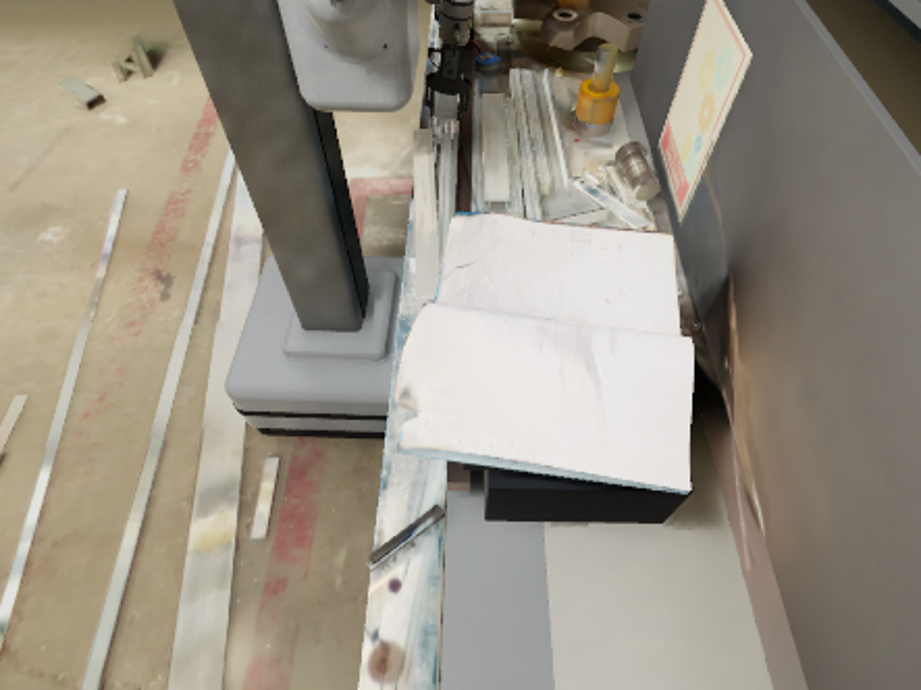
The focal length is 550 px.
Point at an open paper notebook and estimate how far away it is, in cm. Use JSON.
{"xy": [549, 310], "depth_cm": 72.4}
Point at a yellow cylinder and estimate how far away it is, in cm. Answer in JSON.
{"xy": [597, 123], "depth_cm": 116.1}
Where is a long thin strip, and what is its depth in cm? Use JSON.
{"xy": [104, 639], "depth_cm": 133.0}
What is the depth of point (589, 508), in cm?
66.4
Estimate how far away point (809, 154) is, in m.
0.618
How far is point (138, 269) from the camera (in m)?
2.030
